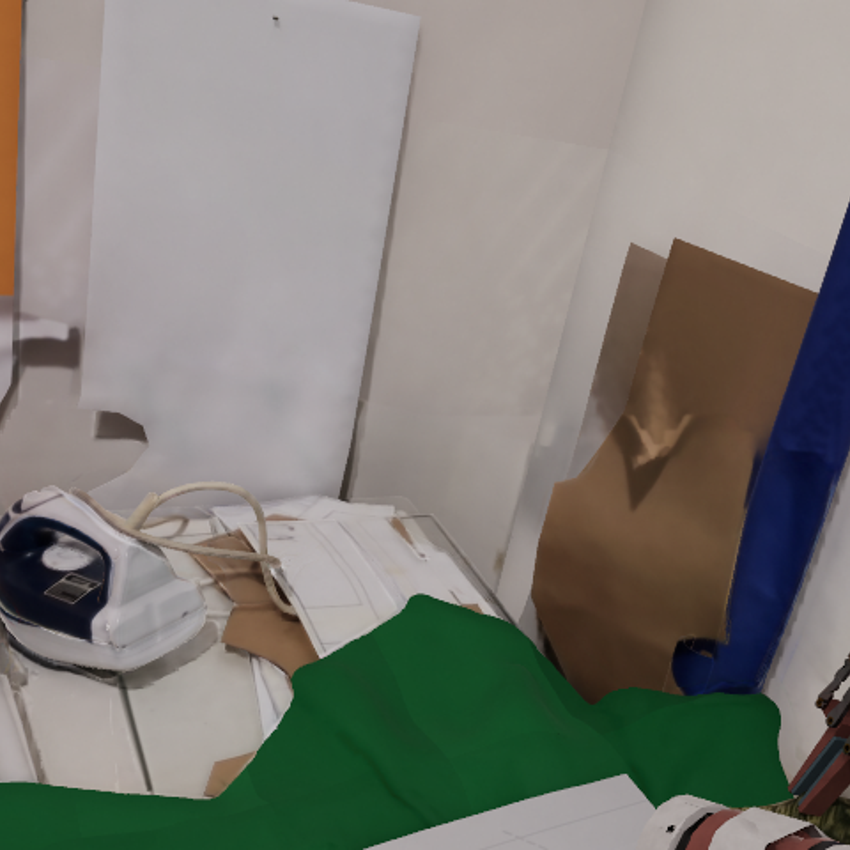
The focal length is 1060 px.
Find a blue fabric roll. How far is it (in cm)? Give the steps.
Pixel: (833, 353)
Endpoints: (774, 426), (847, 455)
Apparent size = √((847 - 774)² + (455 - 426)²) = 79 px
Physical size ≈ 7.1 cm
Distance from the camera = focal length × physical size / apparent size = 1060 × 7.1 / 79 = 95.3 cm
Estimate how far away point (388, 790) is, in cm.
85.6
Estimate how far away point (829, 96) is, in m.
1.059
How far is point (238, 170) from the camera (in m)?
1.130
